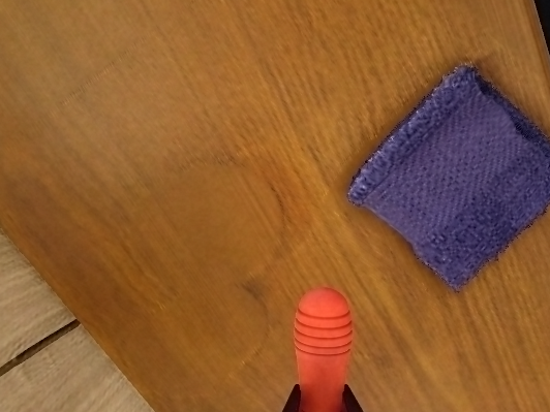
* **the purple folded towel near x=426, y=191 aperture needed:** 10cm
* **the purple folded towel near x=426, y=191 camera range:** 26cm
